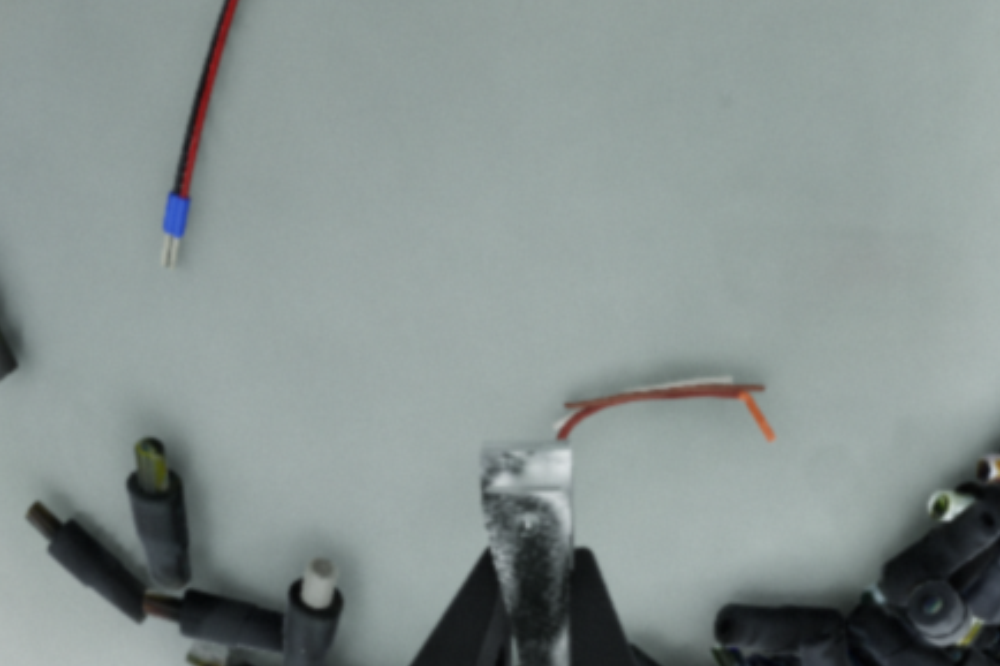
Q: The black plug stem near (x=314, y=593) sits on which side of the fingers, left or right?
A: Left
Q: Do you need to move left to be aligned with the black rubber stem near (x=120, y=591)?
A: Yes
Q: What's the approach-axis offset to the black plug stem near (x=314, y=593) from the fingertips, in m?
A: 0.030 m
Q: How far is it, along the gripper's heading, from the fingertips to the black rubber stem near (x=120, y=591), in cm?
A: 2.3 cm
